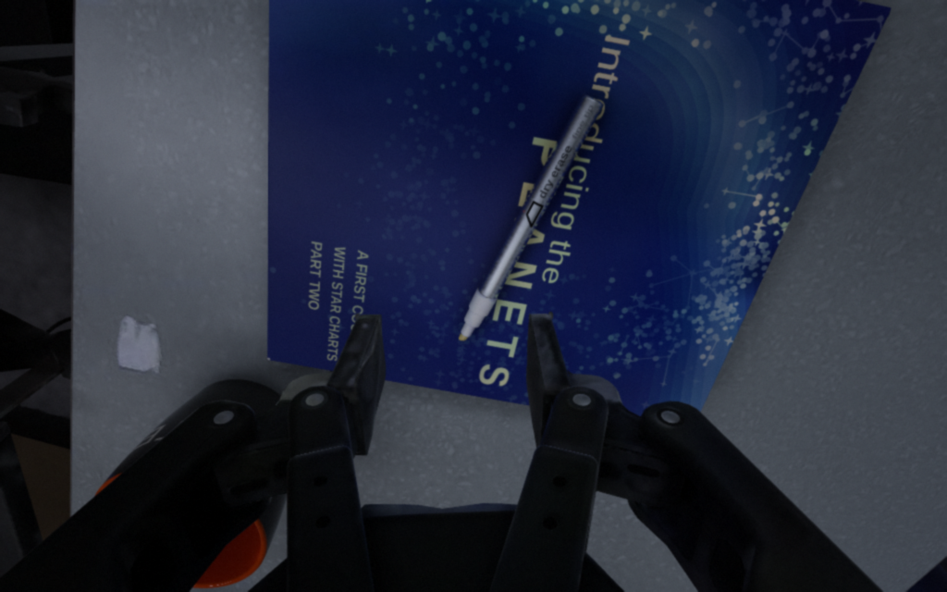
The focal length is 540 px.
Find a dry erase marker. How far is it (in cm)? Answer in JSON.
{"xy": [569, 152], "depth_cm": 22.0}
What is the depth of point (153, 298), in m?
0.310
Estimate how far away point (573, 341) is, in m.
0.272
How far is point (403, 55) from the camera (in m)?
0.215
